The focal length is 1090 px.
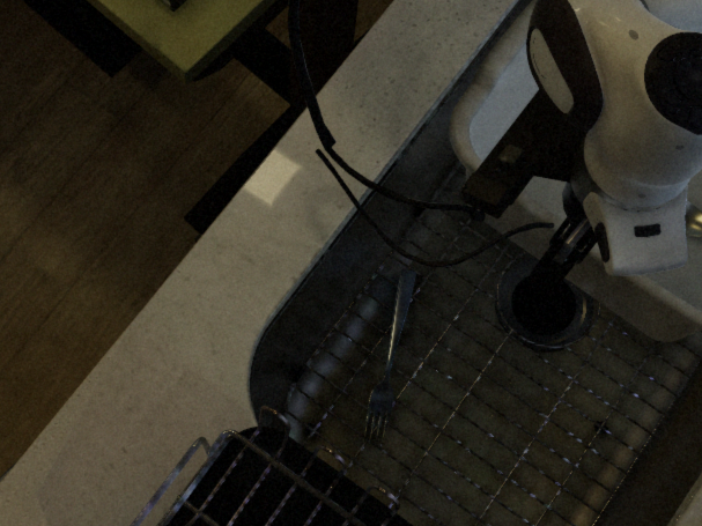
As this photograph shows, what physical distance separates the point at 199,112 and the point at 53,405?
61.1 centimetres

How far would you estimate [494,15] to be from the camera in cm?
110.6

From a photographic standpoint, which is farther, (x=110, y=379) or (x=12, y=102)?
(x=12, y=102)

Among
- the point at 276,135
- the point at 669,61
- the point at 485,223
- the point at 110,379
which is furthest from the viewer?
the point at 276,135

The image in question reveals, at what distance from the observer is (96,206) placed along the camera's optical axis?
6.536 ft

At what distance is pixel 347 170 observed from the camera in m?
0.92

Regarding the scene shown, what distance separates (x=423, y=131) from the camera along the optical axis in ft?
3.55

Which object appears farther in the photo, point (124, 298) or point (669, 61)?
point (124, 298)

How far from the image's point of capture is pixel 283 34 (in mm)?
2123

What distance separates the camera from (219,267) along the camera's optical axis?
3.306ft

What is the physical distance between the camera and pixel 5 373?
1885mm

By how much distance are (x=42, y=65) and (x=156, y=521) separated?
1.37 m

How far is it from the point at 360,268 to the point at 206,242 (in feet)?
0.74

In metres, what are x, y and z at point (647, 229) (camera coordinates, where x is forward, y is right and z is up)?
(0.867, 0.234, 0.026)

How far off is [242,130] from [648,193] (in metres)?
1.30

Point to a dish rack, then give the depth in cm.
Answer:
(246,515), 88.2 cm

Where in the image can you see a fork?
(403,299)

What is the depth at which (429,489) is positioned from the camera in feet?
3.90

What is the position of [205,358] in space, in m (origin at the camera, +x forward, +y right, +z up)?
(0.979, -0.132, -0.087)
